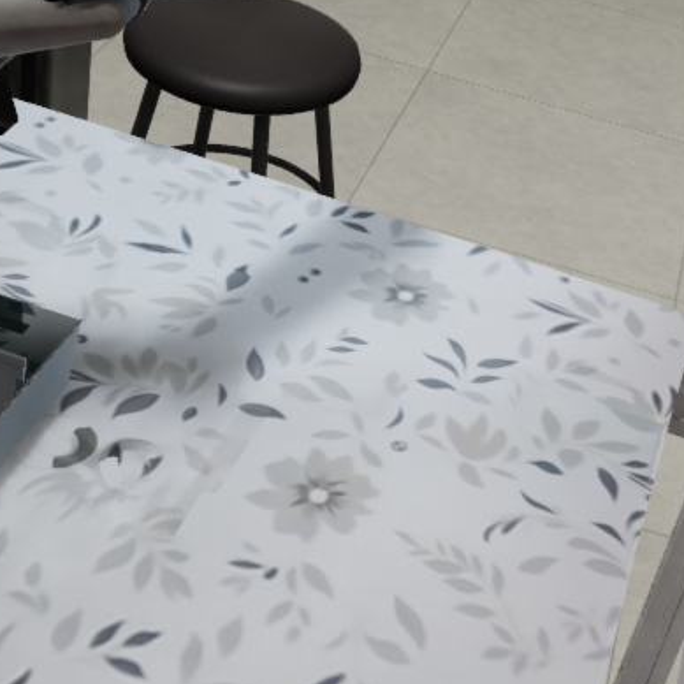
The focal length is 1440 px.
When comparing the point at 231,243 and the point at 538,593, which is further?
the point at 231,243

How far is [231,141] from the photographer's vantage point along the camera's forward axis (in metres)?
2.66

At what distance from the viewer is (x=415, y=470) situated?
2.917 ft

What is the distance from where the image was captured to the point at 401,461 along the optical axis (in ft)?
2.93

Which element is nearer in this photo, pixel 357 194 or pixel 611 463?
pixel 611 463

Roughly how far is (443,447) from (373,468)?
5.3cm

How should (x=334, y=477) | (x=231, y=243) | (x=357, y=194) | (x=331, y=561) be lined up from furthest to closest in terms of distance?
(x=357, y=194)
(x=231, y=243)
(x=334, y=477)
(x=331, y=561)

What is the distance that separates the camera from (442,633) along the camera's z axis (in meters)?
0.79

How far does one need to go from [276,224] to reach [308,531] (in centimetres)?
31.8

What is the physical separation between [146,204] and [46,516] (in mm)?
328

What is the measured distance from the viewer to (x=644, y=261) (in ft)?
8.36

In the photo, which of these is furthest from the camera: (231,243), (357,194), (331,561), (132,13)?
(357,194)

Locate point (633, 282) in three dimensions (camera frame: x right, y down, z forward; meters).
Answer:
(0.510, -0.104, 2.487)

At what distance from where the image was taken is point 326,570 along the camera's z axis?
0.81 m

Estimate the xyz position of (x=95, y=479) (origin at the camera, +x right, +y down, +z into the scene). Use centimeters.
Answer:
(-14.0, 7.8, 84.3)

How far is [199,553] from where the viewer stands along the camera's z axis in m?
0.81

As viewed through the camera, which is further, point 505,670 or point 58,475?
point 58,475

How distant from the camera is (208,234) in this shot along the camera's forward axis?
1058mm

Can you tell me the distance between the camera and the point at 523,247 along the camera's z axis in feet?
8.28

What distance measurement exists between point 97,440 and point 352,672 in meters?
0.22

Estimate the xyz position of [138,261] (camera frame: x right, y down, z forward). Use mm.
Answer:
(-142, -57, 1018)

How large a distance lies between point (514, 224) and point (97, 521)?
72.61 inches

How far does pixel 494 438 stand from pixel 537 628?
0.517ft
